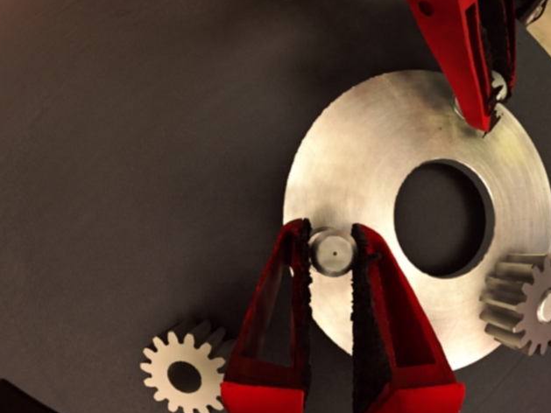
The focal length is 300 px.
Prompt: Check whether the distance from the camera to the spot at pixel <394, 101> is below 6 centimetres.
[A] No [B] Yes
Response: [A]

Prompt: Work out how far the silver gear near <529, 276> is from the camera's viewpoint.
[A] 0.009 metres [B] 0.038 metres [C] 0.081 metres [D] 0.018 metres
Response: [C]

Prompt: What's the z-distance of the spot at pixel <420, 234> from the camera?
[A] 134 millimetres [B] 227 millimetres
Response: [A]

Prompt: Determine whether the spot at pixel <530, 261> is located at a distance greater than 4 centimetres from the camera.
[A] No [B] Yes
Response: [B]

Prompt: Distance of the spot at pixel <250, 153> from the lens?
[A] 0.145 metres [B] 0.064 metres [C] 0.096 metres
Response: [A]

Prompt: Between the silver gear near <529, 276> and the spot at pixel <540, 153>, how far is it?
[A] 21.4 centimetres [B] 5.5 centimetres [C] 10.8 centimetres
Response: [C]

